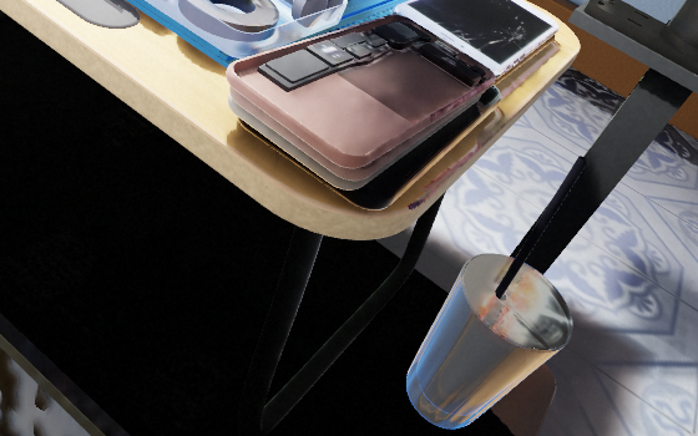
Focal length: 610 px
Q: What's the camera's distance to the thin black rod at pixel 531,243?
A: 17 inches
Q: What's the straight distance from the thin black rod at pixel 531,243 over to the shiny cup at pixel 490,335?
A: 3 inches
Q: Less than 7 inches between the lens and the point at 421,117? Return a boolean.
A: False
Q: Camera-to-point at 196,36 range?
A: 11 inches
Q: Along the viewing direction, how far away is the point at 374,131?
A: 9 inches
